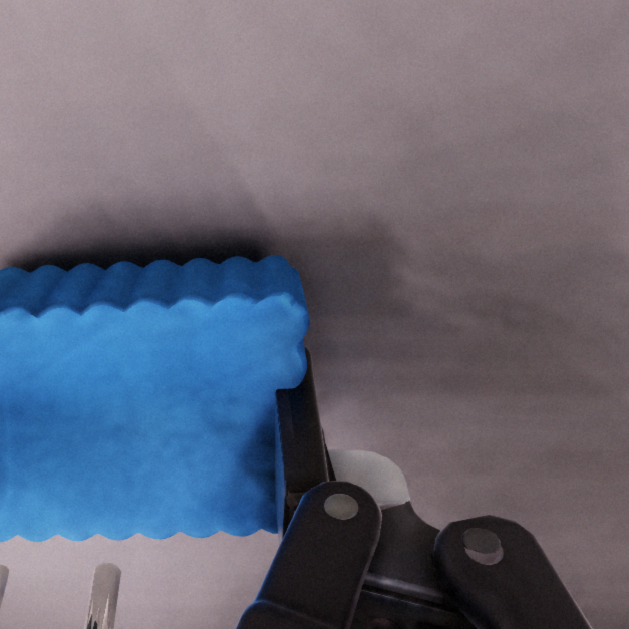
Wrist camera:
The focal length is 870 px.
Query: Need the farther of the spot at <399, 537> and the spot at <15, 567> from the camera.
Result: The spot at <15, 567>.
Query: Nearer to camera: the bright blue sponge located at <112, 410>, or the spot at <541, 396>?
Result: The bright blue sponge located at <112, 410>.
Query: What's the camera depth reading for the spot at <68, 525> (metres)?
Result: 0.156 m.
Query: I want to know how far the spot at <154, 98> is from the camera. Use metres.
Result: 0.162 m.
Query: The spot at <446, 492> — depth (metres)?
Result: 0.203 m.
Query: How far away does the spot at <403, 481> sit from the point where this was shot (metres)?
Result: 0.137 m.
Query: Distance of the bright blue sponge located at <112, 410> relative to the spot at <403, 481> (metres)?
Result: 0.050 m.
